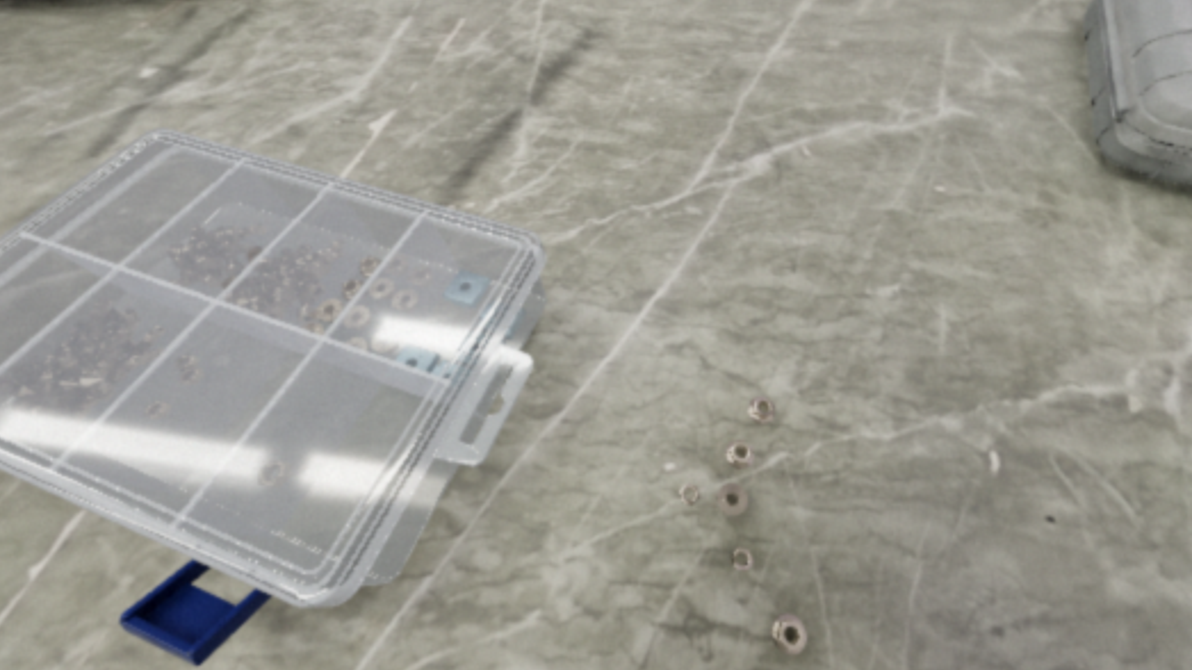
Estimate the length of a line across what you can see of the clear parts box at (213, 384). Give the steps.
True size ≈ 17.5 cm
Edges: (141, 640), (277, 159)
Size in pixels = √((277 - 141)² + (640 - 159)²) = 500 px
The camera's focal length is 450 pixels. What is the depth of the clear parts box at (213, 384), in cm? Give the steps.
Distance from the camera = focal length · true size / size in pixels = 450 · 17.5 / 500 = 15.8 cm
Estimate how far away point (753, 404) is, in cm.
18.8
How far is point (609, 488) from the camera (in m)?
0.175
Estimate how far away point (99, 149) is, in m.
0.267
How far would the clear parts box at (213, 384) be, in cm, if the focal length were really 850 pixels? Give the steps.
Distance from the camera = focal length · true size / size in pixels = 850 · 17.5 / 500 = 29.8 cm
